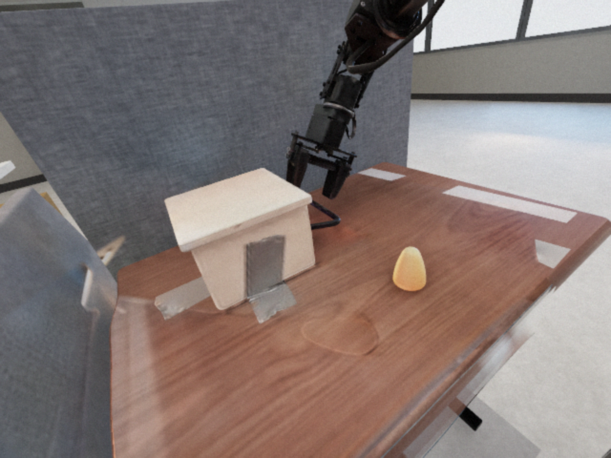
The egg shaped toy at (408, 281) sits 29 centimetres from the camera.
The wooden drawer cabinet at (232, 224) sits 27 centimetres from the camera.
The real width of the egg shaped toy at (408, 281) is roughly 3 centimetres.
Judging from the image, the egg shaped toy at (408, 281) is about 5 centimetres long.
